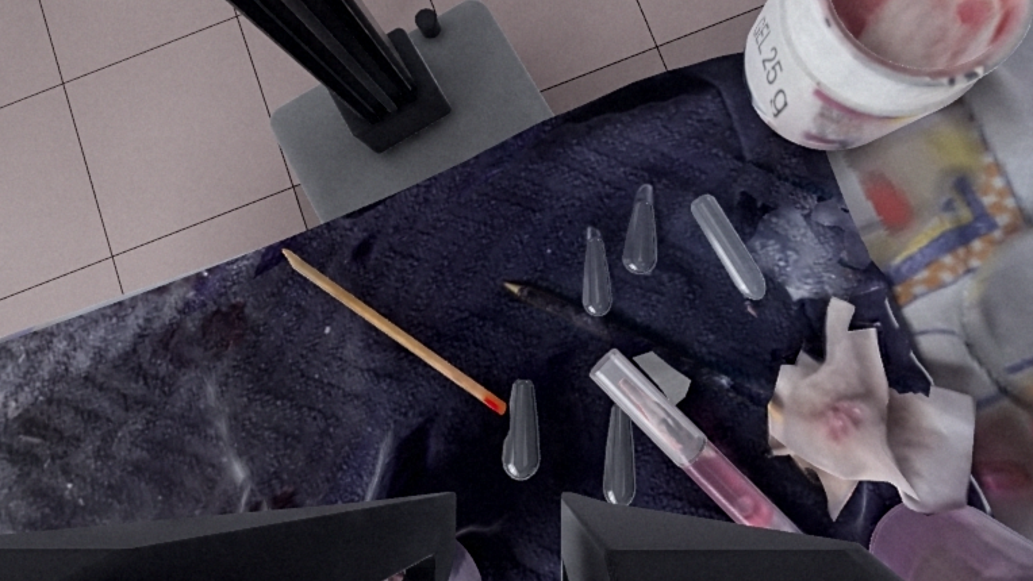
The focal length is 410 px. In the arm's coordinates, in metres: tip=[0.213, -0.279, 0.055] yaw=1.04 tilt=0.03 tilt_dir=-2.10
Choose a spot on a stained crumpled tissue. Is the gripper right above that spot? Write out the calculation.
Stained crumpled tissue: pixel (830, 395)
Spot straight below the gripper: (530, 453)
Error right in the image ≈ 0.097 m
Error up in the image ≈ 0.021 m
Image right, in the arm's axes = (cos(yaw), sin(yaw)) = (cos(1.04), sin(1.04)) = (0.506, 0.862)
Image up, in the arm's axes = (-sin(yaw), cos(yaw)) = (-0.862, 0.506)
Move = error right × image right + error up × image up = 0.097 × (0.506, 0.862) + 0.021 × (-0.862, 0.506) = (0.031, 0.094) m
New position = tip + move = (0.213, -0.279) + (0.031, 0.094) = (0.244, -0.185) m
Distance to move = √(0.031² + 0.094²) = 0.099 m
Lined up (within 0.02 m)? 0.099 ≥ 0.02, so no
